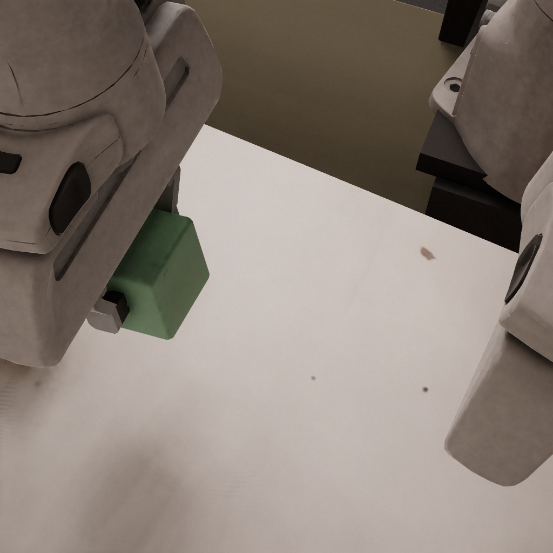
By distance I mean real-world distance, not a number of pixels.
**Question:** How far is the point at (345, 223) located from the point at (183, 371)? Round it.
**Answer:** Roughly 15 centimetres.

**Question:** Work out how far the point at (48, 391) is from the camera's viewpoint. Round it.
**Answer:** Somewhere near 104 centimetres.

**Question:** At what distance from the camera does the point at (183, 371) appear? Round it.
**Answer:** Depth: 106 centimetres.

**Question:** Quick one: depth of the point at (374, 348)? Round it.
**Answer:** Its depth is about 108 centimetres.

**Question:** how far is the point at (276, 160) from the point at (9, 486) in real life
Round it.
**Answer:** My estimate is 29 centimetres.

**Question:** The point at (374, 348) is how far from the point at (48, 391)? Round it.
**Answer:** I'd say 19 centimetres.

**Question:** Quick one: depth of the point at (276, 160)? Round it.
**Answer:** 117 centimetres.

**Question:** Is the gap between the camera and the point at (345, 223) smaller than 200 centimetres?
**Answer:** yes

